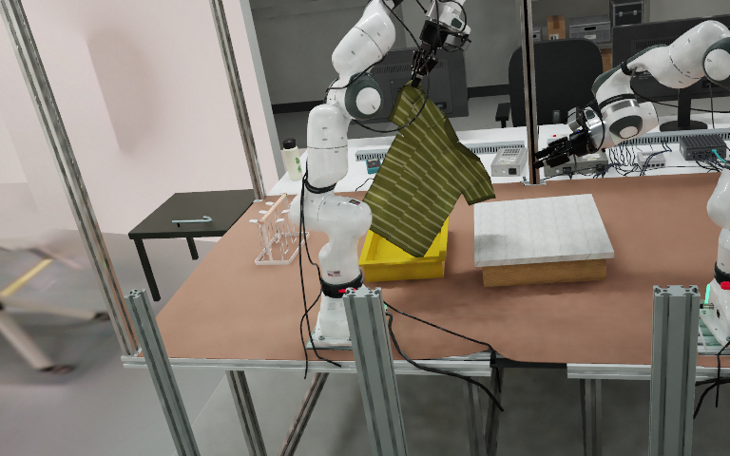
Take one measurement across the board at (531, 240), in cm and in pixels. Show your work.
Physical size ~ 40.0 cm
Edge pixels: (474, 244), (608, 236)
Size in pixels = sqrt((608 - 474)**2 + (244 - 236)**2) = 134 px
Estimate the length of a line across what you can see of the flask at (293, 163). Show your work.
Physical size ~ 20.3 cm
Edge pixels: (288, 137), (297, 180)
Size in pixels = sqrt((297 - 288)**2 + (180 - 137)**2) = 44 px
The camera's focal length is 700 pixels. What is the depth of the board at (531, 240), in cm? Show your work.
Distance = focal length * physical size / size in pixels = 700 * 40.0 / 134 = 209.0 cm
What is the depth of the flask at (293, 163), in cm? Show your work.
Distance = focal length * physical size / size in pixels = 700 * 20.3 / 44 = 323.0 cm
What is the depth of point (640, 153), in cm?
285.0
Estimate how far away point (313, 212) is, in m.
1.90
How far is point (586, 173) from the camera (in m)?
2.83
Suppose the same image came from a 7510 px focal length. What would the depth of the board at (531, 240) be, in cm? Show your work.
Distance = focal length * physical size / size in pixels = 7510 * 40.0 / 134 = 2241.8 cm
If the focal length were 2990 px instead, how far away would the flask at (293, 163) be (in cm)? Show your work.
Distance = focal length * physical size / size in pixels = 2990 * 20.3 / 44 = 1379.5 cm
